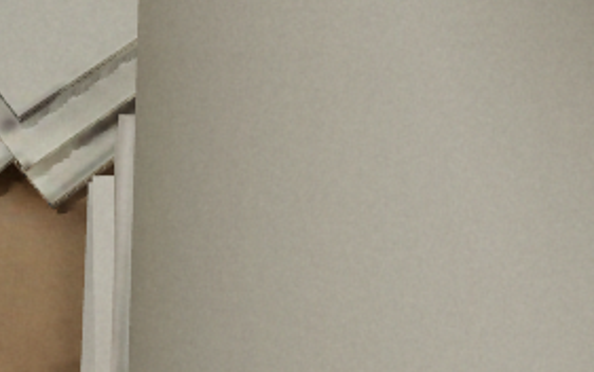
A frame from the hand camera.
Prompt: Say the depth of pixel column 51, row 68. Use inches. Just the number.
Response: 9.3

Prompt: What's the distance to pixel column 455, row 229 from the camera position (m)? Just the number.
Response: 0.115

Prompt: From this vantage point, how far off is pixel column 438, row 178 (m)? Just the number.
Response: 0.117

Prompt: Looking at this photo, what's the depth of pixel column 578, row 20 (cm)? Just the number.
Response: 12.4

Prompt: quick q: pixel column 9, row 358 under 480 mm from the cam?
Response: Yes

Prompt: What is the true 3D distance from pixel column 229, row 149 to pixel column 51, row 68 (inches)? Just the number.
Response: 5.0

